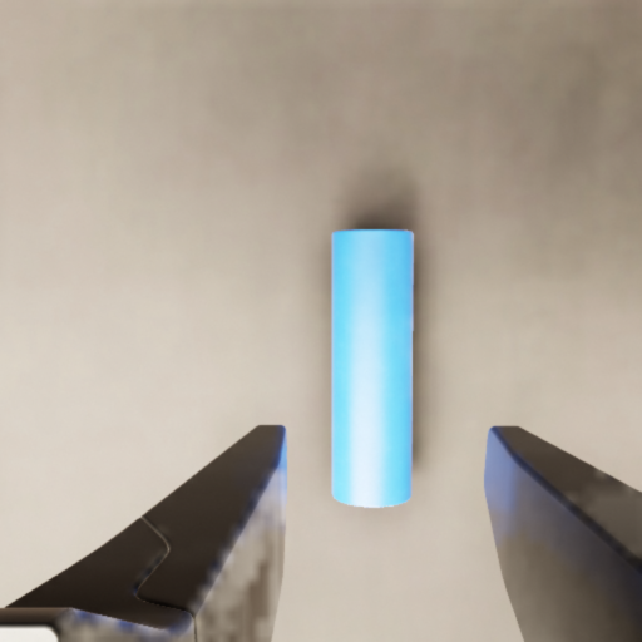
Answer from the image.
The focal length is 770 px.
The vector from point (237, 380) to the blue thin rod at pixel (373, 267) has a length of 37 millimetres.
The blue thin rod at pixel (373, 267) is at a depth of 134 millimetres.
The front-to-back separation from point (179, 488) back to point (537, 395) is 67 millimetres.
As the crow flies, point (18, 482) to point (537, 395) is 104 millimetres.
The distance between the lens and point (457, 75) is 147 millimetres.
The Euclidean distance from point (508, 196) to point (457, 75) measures 25 millimetres.
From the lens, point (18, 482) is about 152 millimetres away.
